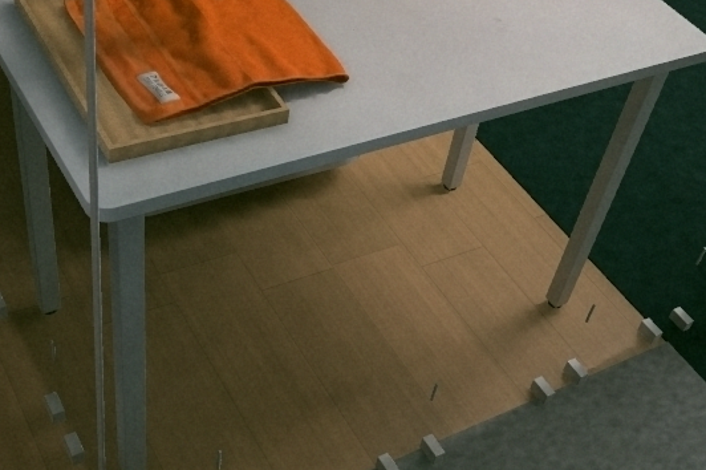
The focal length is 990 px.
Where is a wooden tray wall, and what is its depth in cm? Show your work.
Position in the image: (190, 134)
Endpoints: (107, 154), (283, 115)
Apparent size = sqrt((283 - 107)^2 + (154 - 115)^2) = 180 px
True size: about 26.1 cm
Depth = focal length * true size / apparent size = 990 * 26.1 / 180 = 143.6 cm
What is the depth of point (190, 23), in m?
1.530
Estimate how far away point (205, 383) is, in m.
2.036
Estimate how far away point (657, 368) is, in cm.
227.4
